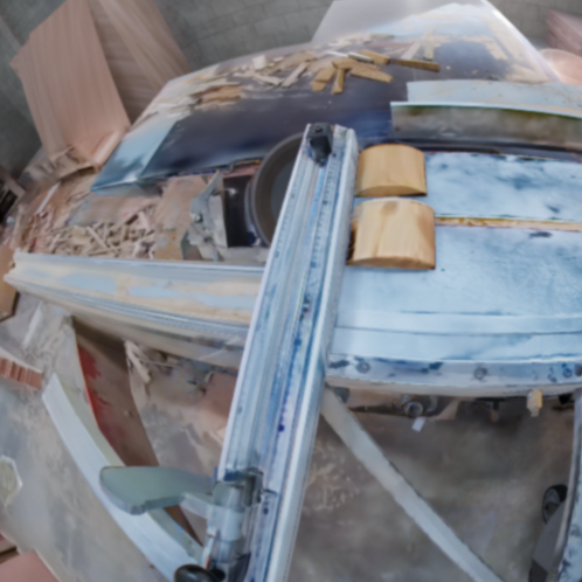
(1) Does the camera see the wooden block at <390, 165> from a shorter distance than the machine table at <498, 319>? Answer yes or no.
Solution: no
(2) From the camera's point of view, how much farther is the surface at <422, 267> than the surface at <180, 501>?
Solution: 145 millimetres
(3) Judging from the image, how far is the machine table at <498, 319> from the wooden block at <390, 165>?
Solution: 295 millimetres
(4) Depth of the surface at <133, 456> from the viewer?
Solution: 917 millimetres
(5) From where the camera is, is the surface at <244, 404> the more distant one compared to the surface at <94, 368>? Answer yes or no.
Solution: no
